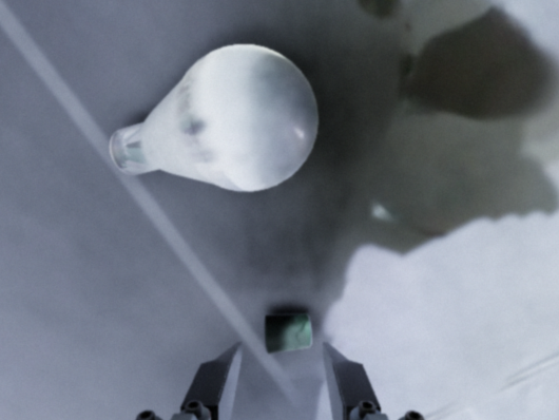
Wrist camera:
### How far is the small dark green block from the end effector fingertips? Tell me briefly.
It measures 12 mm.

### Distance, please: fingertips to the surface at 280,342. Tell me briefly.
Close to 12 mm.

